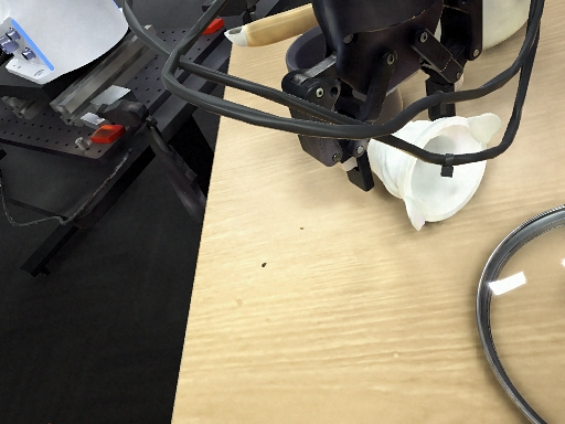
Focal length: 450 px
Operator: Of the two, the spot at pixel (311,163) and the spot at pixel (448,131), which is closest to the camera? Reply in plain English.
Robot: In the depth comparison of the spot at pixel (311,163) and the spot at pixel (448,131), the closer one is the spot at pixel (448,131).
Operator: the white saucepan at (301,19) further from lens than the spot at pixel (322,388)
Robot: Yes
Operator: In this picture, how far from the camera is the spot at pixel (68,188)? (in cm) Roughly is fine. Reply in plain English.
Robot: Measured from the camera, the spot at pixel (68,188) is 57 cm away.
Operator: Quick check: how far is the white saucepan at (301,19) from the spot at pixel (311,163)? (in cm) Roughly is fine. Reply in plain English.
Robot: distance from the white saucepan at (301,19) to the spot at pixel (311,163) is roughly 14 cm
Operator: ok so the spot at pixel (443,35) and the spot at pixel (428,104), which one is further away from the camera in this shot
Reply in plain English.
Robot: In terms of distance to the camera, between the spot at pixel (443,35) and the spot at pixel (428,104) the larger belongs to the spot at pixel (443,35).
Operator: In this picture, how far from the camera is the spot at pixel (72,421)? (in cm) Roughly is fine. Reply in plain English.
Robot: Seen from the camera, the spot at pixel (72,421) lies at a depth of 119 cm.
